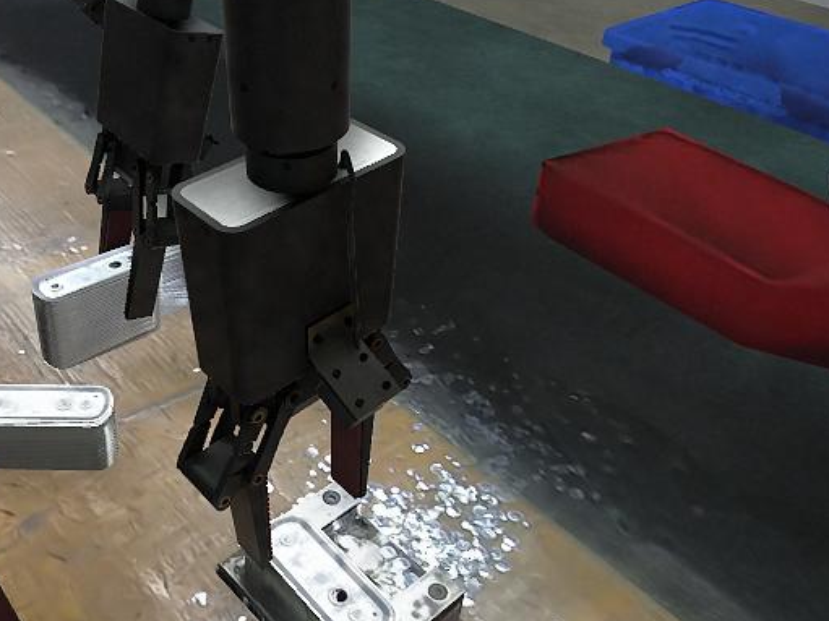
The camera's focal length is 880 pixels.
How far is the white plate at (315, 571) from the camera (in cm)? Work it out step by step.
Physical span ≈ 3.7 cm
Edge pixels: (303, 600), (346, 559)
Span in pixels = √((346 − 303)² + (600 − 559)²) = 59 px
Depth = focal length × physical span / span in pixels = 880 × 3.7 / 59 = 55.2 cm
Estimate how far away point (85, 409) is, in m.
0.62
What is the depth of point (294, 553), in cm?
52.6
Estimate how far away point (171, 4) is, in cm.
58.1
